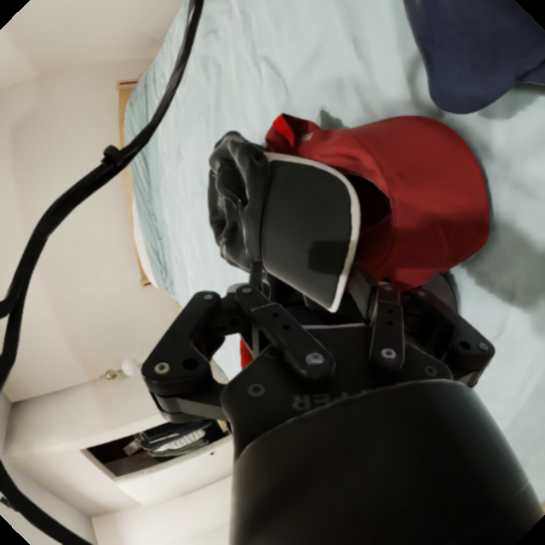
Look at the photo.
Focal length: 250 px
* **forward gap from fingertips along the tool axis to the black cap located at column 295, row 211 (cm):** 3
* **required lateral move for the surface at column 232, row 220:** left
* **the surface at column 438, row 111 fingertip range (cm):** 18
* **the surface at column 247, row 238 side-to-side offset from the jaws (cm):** 4 left
* **in-hand camera vertical offset from the gripper axis to the black cap located at column 295, row 211 (cm):** 4 up
